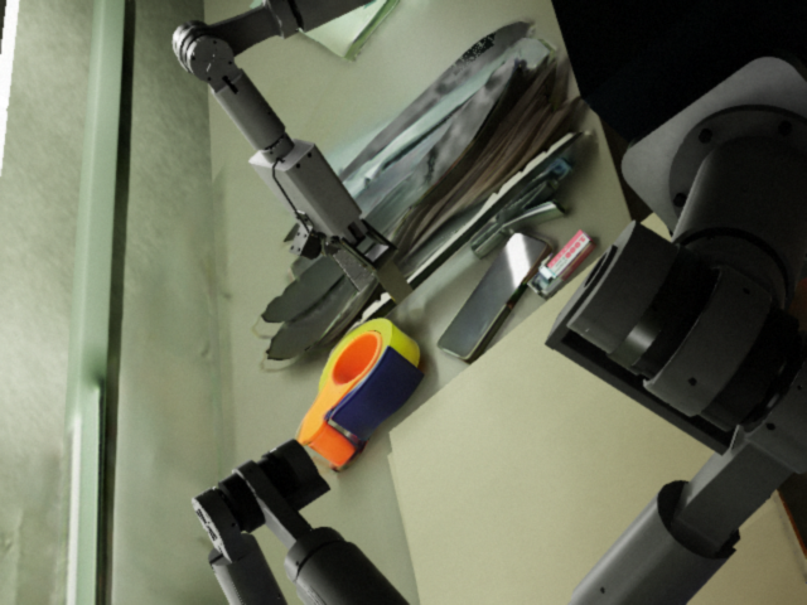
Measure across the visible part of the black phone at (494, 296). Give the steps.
True span: about 16.3 cm
Opposite edges: (452, 356), (537, 238)
Apparent span = sqrt((537 - 452)^2 + (356 - 238)^2) = 145 px
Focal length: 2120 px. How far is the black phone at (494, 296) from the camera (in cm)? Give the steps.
Depth = focal length * true span / apparent span = 2120 * 16.3 / 145 = 238.3 cm
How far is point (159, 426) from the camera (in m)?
2.719
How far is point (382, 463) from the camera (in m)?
2.346
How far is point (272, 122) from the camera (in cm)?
217.4
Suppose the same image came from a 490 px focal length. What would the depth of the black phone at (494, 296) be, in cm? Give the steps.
Depth = focal length * true span / apparent span = 490 * 16.3 / 145 = 55.1 cm
